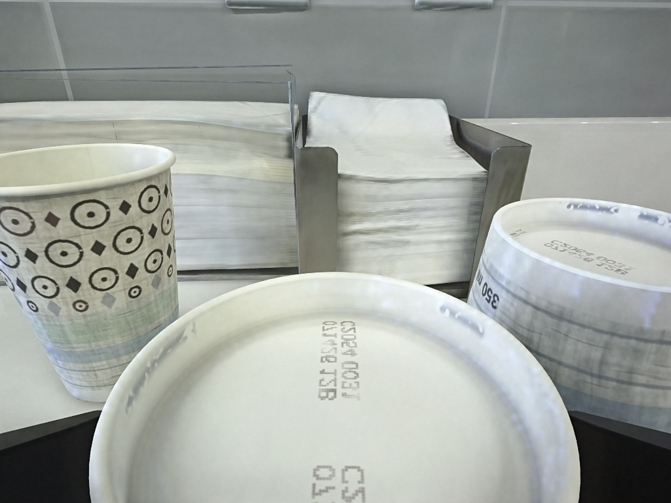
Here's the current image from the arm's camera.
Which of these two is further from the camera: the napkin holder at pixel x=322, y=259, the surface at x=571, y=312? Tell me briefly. the napkin holder at pixel x=322, y=259
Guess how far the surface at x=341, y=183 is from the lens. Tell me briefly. Roughly 253 mm from the viewpoint.
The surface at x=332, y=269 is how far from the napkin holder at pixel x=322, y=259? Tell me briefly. I get 10 mm.
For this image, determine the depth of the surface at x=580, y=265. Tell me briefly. 104 mm.
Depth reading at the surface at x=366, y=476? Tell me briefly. It's roughly 51 mm from the lens.
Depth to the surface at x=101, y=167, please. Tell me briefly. 217 mm, roughly.
